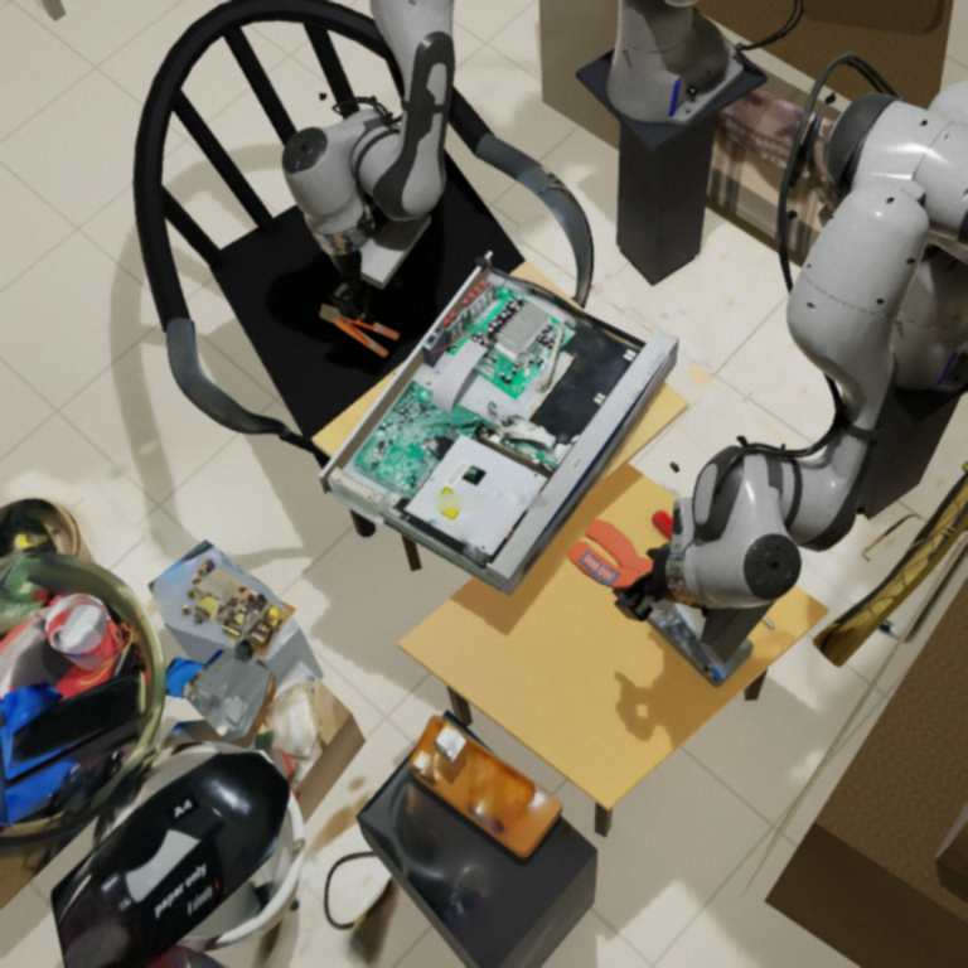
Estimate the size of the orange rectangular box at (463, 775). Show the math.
Actual size ~ 21.2 cm
Edge pixels: (417, 743), (546, 832)
Size in pixels = sqrt((546 - 417)**2 + (832 - 743)**2) = 157 px
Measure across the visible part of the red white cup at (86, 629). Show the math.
Actual size ~ 9.8 cm
Edge pixels: (63, 654), (106, 610)
Size in pixels = sqrt((106 - 63)**2 + (654 - 610)**2) = 62 px
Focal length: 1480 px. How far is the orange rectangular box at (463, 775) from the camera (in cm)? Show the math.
Depth = focal length * actual size / size in pixels = 1480 * 21.2 / 157 = 199.8 cm
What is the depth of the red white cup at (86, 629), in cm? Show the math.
Depth = focal length * actual size / size in pixels = 1480 * 9.8 / 62 = 233.9 cm
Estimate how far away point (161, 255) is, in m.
2.19
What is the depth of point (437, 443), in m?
2.10
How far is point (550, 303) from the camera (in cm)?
222.4
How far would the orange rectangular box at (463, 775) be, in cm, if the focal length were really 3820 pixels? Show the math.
Depth = focal length * actual size / size in pixels = 3820 * 21.2 / 157 = 515.8 cm
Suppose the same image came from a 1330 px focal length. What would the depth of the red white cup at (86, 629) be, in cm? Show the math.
Depth = focal length * actual size / size in pixels = 1330 * 9.8 / 62 = 210.2 cm
